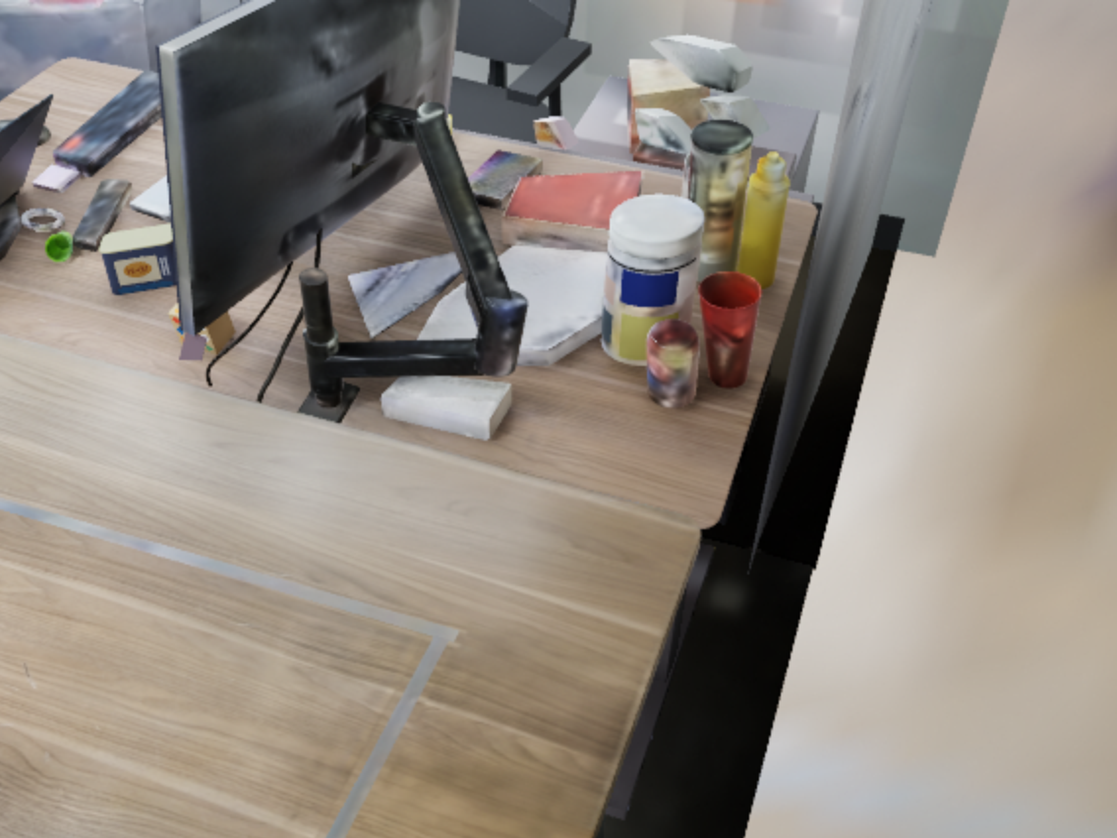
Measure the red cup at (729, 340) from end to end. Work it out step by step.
Real size ≈ 15.5 cm
Edges: (729, 271), (729, 389)
Size in the image = 389 - 271 = 118 px
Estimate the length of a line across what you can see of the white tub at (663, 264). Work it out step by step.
Real size ≈ 11.8 cm
Edges: (606, 275), (695, 284)
Size in the image = sqrt((695 - 606)^2 + (284 - 275)^2) = 89 px
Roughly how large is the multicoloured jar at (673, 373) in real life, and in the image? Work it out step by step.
Real size ≈ 11.8 cm
Edges: (673, 318), (673, 408)
Size in the image = 408 - 318 = 90 px
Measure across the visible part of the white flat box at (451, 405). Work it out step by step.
Real size ≈ 16.3 cm
Edges: (381, 398), (507, 412)
Size in the image = sqrt((507 - 381)^2 + (412 - 398)^2) = 127 px
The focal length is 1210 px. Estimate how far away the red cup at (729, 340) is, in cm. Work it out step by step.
Distance = focal length * real size / size in the image = 1210 * 15.5 / 118 = 158.9 cm
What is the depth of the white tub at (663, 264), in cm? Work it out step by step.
Distance = focal length * real size / size in the image = 1210 * 11.8 / 89 = 160.4 cm
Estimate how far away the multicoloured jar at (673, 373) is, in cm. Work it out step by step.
Distance = focal length * real size / size in the image = 1210 * 11.8 / 90 = 158.6 cm
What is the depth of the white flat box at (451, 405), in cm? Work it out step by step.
Distance = focal length * real size / size in the image = 1210 * 16.3 / 127 = 155.3 cm
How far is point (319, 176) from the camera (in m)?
1.530
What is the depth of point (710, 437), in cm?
154.4
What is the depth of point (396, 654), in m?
1.264
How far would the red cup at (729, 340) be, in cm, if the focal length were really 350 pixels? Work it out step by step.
Distance = focal length * real size / size in the image = 350 * 15.5 / 118 = 46.0 cm
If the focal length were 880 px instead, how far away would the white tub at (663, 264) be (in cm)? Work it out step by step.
Distance = focal length * real size / size in the image = 880 * 11.8 / 89 = 116.7 cm
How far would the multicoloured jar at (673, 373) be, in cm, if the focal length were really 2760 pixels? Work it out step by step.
Distance = focal length * real size / size in the image = 2760 * 11.8 / 90 = 361.9 cm
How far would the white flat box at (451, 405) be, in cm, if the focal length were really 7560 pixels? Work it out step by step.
Distance = focal length * real size / size in the image = 7560 * 16.3 / 127 = 970.3 cm
